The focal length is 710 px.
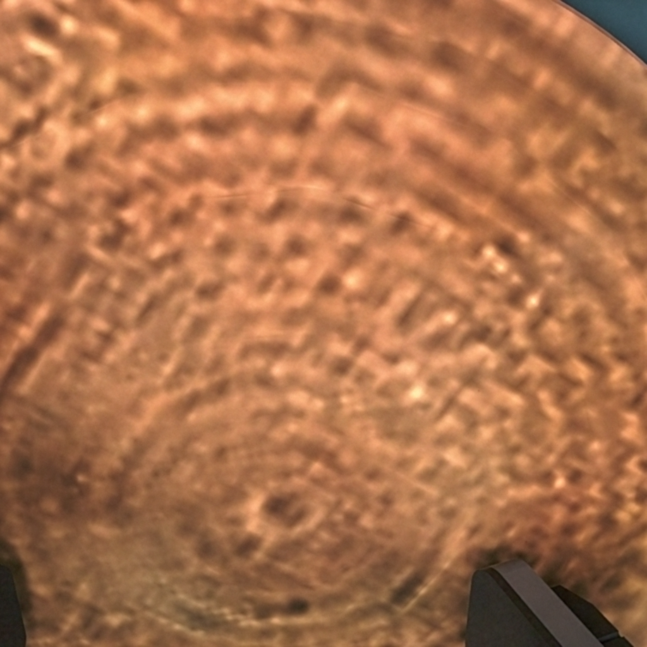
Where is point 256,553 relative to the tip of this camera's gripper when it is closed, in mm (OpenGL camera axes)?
(2, 1, 20)

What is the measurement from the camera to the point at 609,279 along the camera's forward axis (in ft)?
0.308

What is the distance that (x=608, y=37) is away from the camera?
0.082 m

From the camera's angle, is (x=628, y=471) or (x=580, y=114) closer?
(x=580, y=114)

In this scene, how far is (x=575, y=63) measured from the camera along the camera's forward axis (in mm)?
83

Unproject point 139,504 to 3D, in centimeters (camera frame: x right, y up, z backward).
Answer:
(-2.8, -2.8, -10.9)

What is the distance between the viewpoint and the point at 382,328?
9.7cm

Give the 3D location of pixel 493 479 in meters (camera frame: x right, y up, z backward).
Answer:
(0.025, -0.023, -0.107)

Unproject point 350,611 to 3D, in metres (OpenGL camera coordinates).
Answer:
(0.005, -0.048, -0.118)

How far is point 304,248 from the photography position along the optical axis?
0.092 meters

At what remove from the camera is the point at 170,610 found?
0.118 meters

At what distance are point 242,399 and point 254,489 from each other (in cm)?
1.6

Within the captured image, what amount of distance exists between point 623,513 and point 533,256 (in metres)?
0.045

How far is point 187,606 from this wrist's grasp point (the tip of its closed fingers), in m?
0.020

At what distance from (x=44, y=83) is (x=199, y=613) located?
85 mm

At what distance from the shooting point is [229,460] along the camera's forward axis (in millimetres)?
106

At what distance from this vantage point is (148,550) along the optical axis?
0.370ft

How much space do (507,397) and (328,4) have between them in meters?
0.057

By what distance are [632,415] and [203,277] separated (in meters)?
0.064

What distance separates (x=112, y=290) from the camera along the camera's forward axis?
0.311 feet

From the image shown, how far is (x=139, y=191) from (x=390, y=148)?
0.104 ft

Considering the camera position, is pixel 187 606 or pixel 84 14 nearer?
pixel 84 14

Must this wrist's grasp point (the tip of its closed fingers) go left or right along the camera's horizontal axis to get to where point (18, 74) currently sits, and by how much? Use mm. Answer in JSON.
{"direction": "left", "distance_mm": 23}
